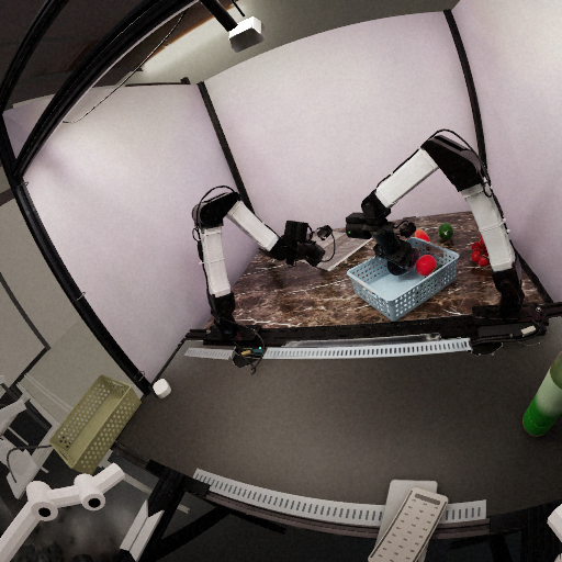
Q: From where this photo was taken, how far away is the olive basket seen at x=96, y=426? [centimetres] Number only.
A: 65.0
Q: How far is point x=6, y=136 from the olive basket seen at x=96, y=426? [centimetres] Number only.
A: 85.9
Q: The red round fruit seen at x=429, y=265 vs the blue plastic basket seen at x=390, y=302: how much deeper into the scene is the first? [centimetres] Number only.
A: 10.7
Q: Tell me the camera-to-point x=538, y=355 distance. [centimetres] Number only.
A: 40.7
